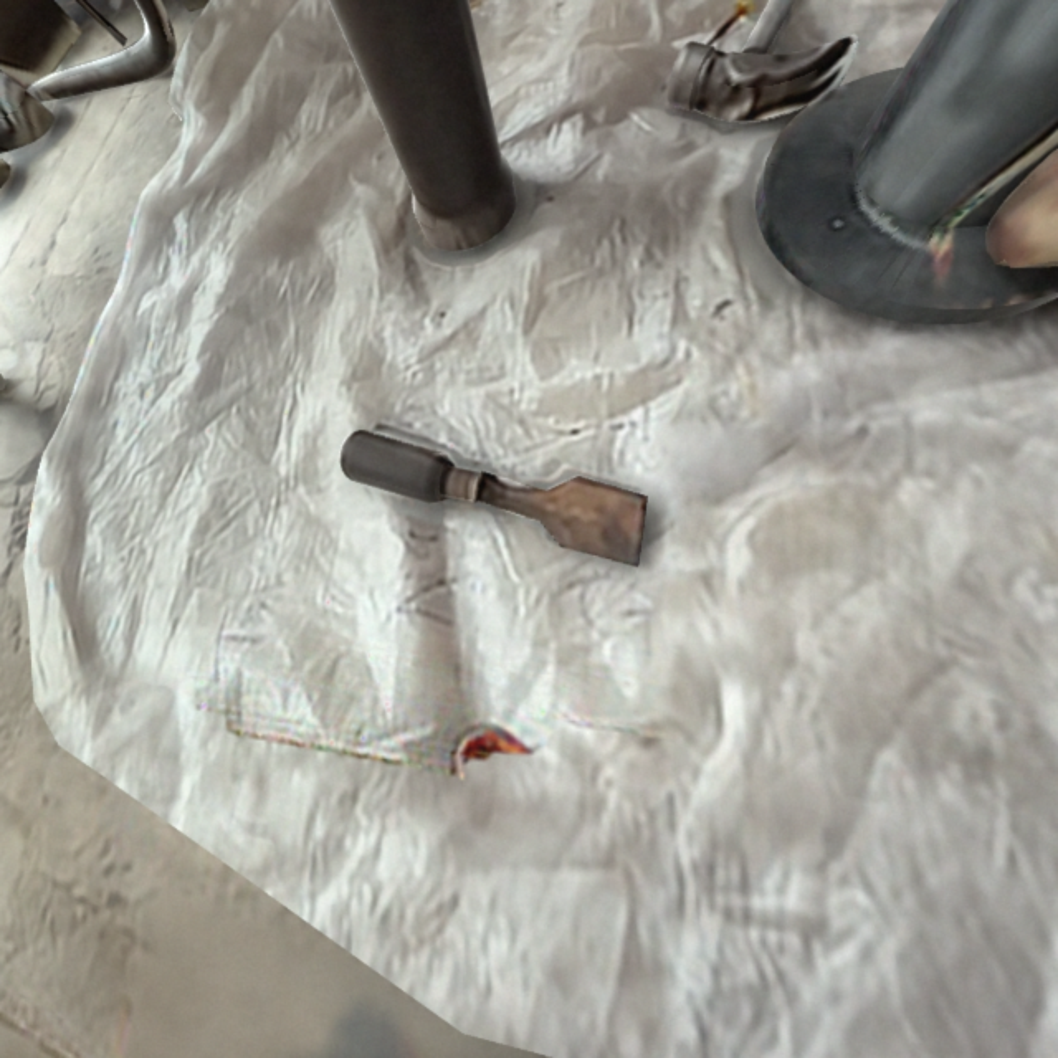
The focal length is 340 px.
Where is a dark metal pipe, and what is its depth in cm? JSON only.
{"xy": [463, 200], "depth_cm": 23.6}
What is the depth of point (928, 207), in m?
0.177
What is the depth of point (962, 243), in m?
0.178
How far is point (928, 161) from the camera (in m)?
0.166
